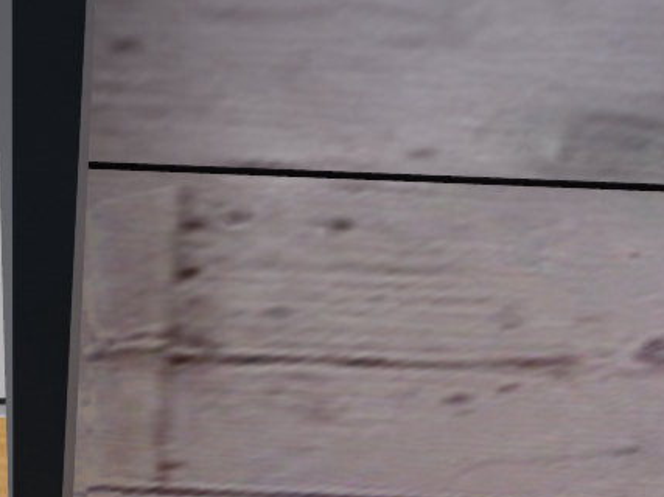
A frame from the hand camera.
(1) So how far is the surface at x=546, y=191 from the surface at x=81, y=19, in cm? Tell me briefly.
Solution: Roughly 11.5 centimetres in a straight line.
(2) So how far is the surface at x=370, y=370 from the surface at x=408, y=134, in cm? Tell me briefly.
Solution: Roughly 6.7 centimetres in a straight line.
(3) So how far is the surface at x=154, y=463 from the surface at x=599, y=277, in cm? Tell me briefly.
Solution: Roughly 11.6 centimetres in a straight line.
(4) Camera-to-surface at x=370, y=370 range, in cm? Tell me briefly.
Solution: Roughly 29.4 centimetres from the viewpoint.
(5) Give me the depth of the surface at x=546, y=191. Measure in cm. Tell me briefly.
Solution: Roughly 26.0 centimetres from the viewpoint.
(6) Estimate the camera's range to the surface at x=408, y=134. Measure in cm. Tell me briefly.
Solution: Somewhere near 24.8 centimetres.
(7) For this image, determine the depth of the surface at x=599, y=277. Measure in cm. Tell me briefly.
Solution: 27.7 centimetres, roughly.
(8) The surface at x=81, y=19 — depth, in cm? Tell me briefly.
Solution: Estimated at 17.5 centimetres.
